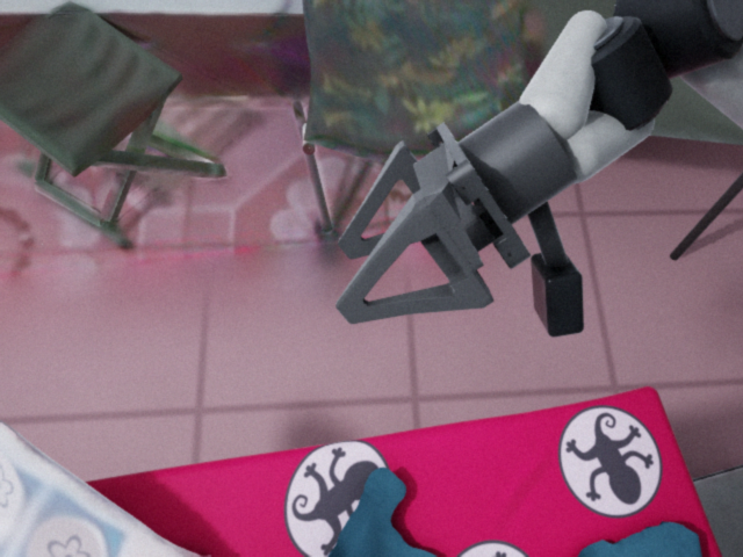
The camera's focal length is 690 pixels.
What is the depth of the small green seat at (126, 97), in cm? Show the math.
Real size ≈ 27.2 cm
Edges: (30, 143), (180, 73)
Size in pixels = sqrt((180 - 30)^2 + (143 - 73)^2) = 166 px
Distance from the camera = focal length * real size / size in pixels = 690 * 27.2 / 166 = 113.1 cm
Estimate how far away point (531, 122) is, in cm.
36.9
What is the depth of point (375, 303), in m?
0.367
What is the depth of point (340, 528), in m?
0.711
